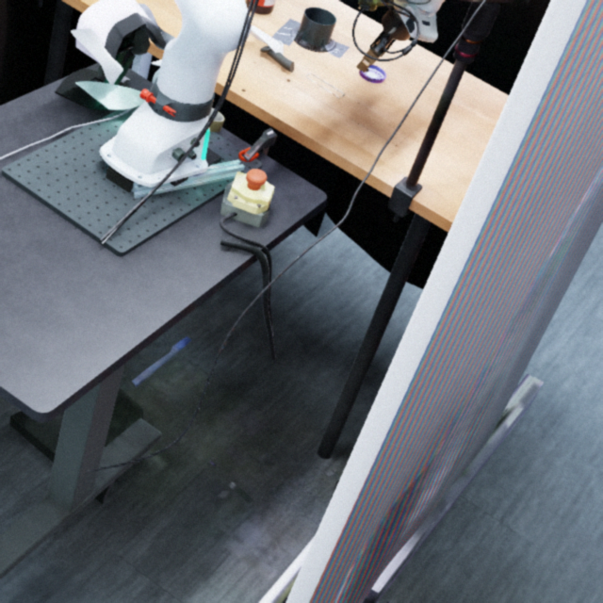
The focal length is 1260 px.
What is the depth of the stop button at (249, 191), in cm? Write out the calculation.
Physical size ~ 10.7 cm
Edge pixels: (240, 221), (257, 168)
Apparent size = sqrt((257 - 240)**2 + (221 - 168)**2) = 56 px
Depth = focal length * physical size / apparent size = 1260 * 10.7 / 56 = 240.8 cm
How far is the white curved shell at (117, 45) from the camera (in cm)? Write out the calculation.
Physical size ~ 20.8 cm
Edge pixels: (93, 97), (137, 3)
Apparent size = sqrt((137 - 93)**2 + (97 - 3)**2) = 104 px
Depth = focal length * physical size / apparent size = 1260 * 20.8 / 104 = 252.0 cm
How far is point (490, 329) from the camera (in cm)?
206.6
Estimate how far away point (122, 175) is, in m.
2.41
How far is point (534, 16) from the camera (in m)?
3.26
